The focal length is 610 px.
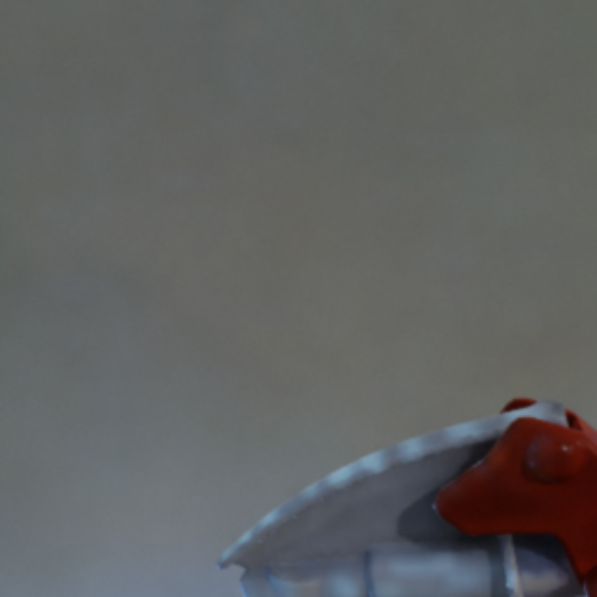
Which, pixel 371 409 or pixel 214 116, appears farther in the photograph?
pixel 371 409

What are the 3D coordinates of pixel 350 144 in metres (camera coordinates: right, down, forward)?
(0.037, -0.101, 0.427)

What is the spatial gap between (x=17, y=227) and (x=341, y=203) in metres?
0.20

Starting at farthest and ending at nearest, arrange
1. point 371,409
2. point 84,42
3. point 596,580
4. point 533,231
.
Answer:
point 533,231 > point 371,409 > point 84,42 > point 596,580

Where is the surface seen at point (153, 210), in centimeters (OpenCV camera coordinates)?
(-8.4, -4.9, 37.8)

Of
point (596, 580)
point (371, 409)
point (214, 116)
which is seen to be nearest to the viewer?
point (596, 580)

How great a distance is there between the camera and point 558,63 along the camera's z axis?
49.5 centimetres

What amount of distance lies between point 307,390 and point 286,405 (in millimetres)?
19

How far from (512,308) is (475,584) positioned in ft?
1.49

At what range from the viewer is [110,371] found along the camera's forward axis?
0.38m

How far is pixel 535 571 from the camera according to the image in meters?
0.09

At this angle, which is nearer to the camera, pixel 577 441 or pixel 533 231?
pixel 577 441

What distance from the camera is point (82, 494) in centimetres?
37.8

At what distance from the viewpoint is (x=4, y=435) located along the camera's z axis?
356mm

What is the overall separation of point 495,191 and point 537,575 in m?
0.44

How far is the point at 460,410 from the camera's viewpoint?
505 mm

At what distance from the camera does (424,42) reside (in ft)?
1.45

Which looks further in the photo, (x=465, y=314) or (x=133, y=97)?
(x=465, y=314)

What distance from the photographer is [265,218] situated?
40.8 cm

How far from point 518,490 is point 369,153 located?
0.37 meters

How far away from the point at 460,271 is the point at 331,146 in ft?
0.48

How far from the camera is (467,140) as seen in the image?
0.47 meters

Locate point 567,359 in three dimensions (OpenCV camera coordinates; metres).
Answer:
(0.255, 0.058, 0.555)
